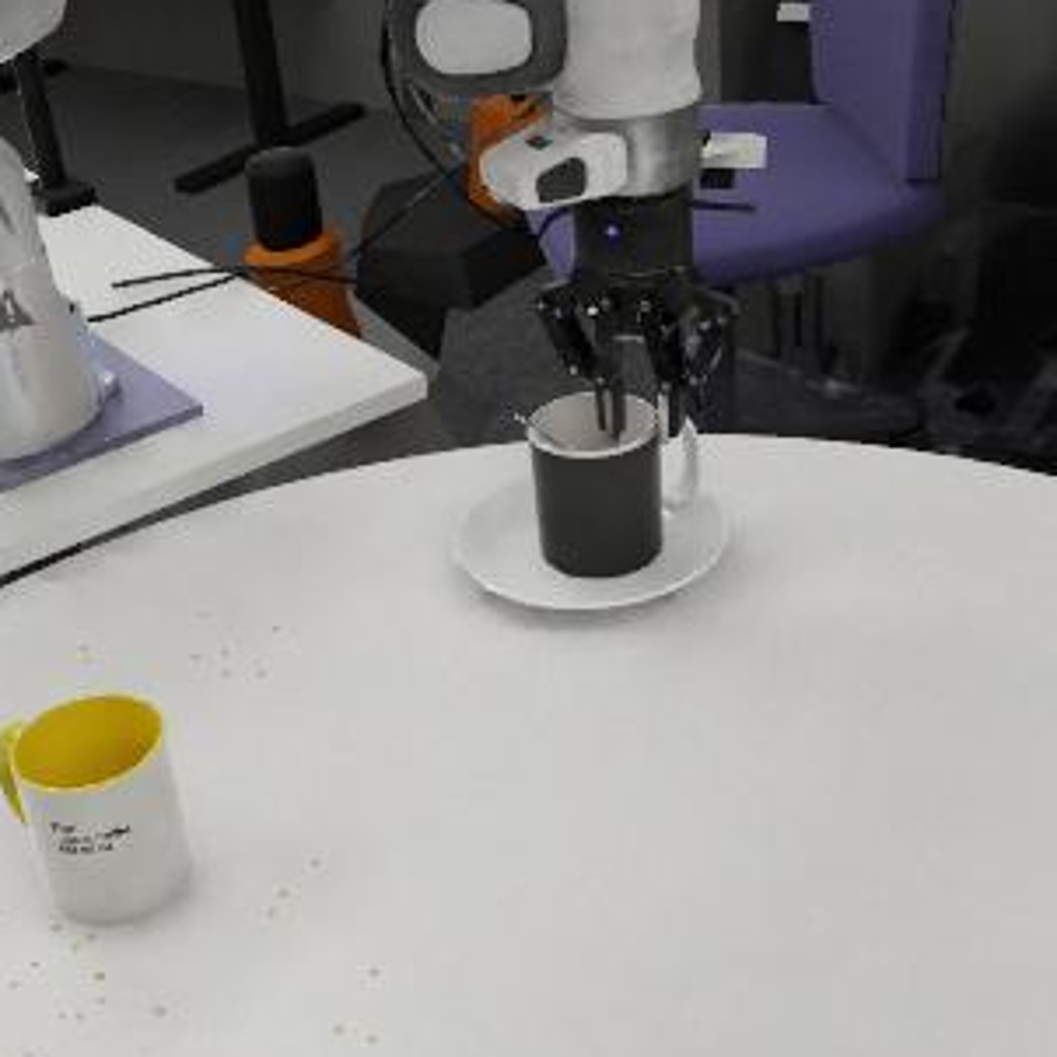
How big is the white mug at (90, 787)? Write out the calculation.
Real size: about 12.3 cm
Edge pixels: (68, 700), (124, 923)
Size in the image = sqrt((124 - 68)^2 + (923 - 700)^2) = 230 px
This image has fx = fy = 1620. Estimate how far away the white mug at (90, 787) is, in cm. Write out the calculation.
Depth = focal length * real size / size in the image = 1620 * 12.3 / 230 = 86.6 cm
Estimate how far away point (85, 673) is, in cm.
107.7
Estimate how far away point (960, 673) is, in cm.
97.8
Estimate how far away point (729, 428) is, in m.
2.425
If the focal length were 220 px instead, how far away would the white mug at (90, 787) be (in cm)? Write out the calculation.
Depth = focal length * real size / size in the image = 220 * 12.3 / 230 = 11.8 cm
